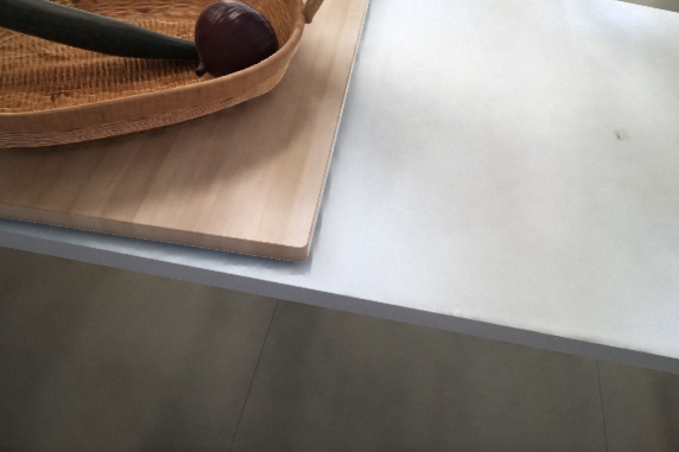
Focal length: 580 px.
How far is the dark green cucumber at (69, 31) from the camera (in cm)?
53.4
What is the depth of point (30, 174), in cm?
48.4
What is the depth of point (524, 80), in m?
0.716
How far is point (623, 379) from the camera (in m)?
1.056
